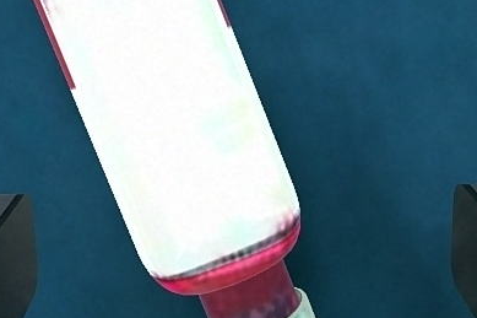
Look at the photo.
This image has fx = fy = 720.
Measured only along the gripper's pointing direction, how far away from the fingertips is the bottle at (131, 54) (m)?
It's 0.08 m.
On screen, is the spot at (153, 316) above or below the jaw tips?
In the frame, the spot at (153, 316) is below the jaw tips.
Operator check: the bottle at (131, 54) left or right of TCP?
It's left for the bottle at (131, 54).
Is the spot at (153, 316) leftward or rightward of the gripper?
Looks like left.
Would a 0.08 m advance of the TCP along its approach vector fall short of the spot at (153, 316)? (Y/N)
Y
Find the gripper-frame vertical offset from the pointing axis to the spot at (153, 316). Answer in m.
You'd move 0.10 m down.
